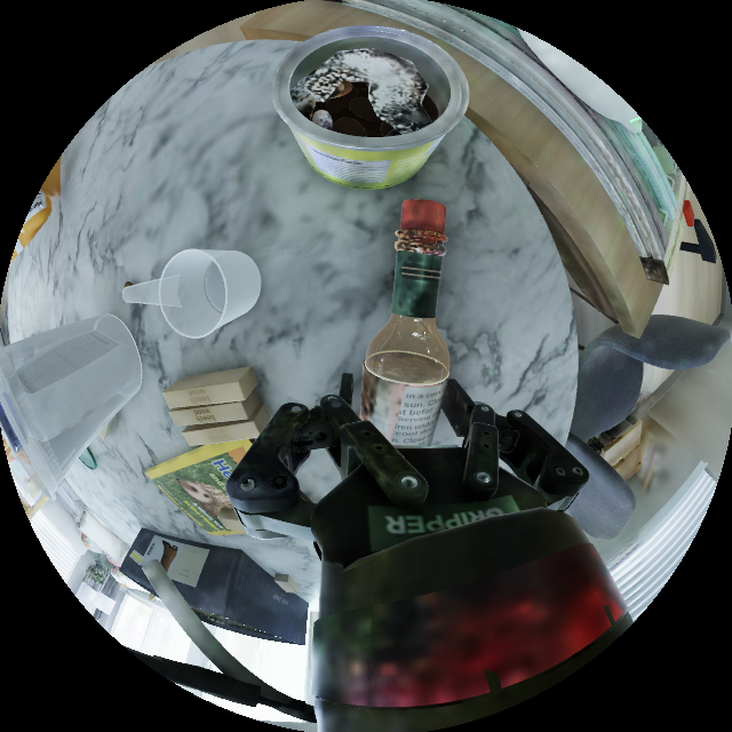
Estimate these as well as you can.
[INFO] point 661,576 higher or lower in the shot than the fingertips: lower
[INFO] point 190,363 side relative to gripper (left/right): left
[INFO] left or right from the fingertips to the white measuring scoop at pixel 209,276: left
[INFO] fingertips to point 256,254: left 0.09 metres, up 0.09 metres, forward 0.01 metres
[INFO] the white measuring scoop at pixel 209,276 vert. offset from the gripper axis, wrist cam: up 0.08 metres
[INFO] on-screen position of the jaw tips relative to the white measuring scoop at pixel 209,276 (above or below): below
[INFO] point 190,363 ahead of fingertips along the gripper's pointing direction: 0.01 metres
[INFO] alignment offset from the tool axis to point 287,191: left 0.07 metres, up 0.13 metres
